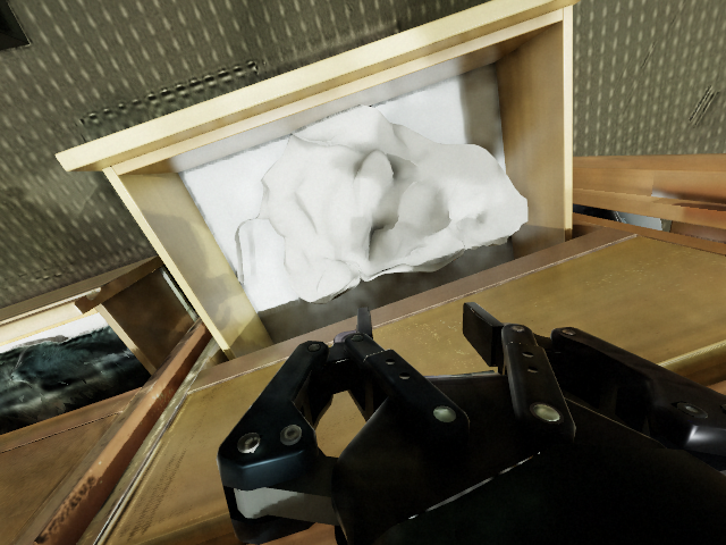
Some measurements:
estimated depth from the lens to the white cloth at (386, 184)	43.4 cm
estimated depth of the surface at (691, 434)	6.7 cm
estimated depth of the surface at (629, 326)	23.0 cm
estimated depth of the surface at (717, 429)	6.5 cm
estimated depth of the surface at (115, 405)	35.7 cm
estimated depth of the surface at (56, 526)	23.6 cm
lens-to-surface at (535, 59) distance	37.4 cm
